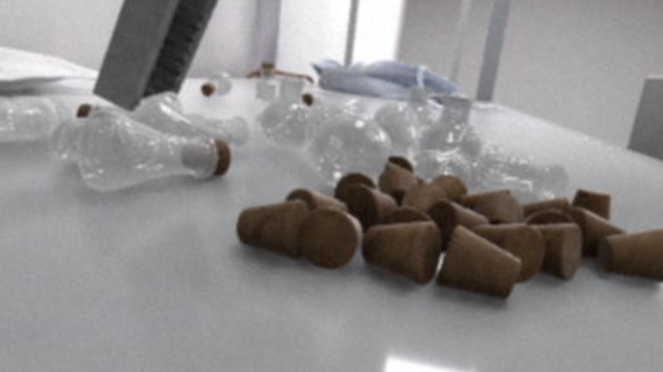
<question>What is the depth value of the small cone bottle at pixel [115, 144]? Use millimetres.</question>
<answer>Roughly 96 mm</answer>
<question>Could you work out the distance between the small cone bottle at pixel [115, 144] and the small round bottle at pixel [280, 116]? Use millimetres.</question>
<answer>Roughly 78 mm</answer>
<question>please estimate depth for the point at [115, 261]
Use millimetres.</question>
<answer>Roughly 68 mm</answer>
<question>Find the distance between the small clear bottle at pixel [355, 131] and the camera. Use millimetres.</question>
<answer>Roughly 115 mm</answer>
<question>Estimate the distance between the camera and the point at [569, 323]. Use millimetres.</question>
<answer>Roughly 66 mm</answer>
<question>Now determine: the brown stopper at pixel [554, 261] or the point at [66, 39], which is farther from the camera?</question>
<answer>The point at [66, 39]</answer>
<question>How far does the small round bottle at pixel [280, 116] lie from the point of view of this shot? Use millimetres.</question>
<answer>Roughly 168 mm</answer>
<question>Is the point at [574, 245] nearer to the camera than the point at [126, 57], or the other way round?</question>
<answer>The point at [574, 245]</answer>
